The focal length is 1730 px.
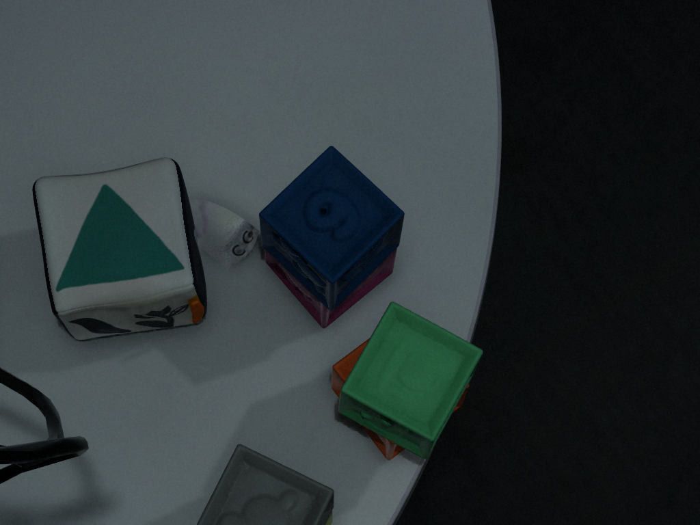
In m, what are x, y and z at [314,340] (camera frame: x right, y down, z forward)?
(-0.020, 0.045, 0.994)

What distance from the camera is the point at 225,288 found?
3.286ft

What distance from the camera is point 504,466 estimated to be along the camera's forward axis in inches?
67.92

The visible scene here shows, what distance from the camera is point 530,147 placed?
6.001 ft

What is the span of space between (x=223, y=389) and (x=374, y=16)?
248mm

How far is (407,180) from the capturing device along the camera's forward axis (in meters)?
1.023

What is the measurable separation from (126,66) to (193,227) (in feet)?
0.470

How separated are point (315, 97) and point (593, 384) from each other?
79.5 centimetres

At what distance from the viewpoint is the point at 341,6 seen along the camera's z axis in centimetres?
105.5

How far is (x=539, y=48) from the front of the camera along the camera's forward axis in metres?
1.864

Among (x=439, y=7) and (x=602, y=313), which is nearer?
(x=439, y=7)

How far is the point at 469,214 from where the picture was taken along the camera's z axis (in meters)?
1.017

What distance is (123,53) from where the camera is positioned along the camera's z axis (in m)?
1.043

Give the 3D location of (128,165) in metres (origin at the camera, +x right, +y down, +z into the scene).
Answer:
(-0.131, -0.058, 1.022)

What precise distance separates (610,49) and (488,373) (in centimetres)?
38.6

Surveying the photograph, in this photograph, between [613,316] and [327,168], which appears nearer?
[327,168]

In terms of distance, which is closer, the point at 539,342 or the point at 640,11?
the point at 539,342
